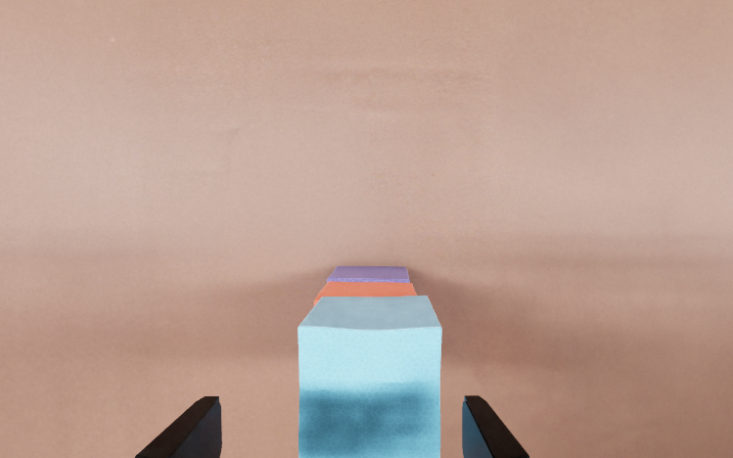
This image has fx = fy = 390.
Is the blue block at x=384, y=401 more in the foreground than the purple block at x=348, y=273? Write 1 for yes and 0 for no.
1
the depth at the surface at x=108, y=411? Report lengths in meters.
0.359 m or so.
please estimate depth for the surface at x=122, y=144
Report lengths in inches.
13.6 in, roughly.
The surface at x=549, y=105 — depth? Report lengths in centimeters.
Close to 32.8 cm.
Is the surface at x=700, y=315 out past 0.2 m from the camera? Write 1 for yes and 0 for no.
1
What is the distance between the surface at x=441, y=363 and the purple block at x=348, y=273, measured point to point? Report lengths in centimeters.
Around 12.1 cm.
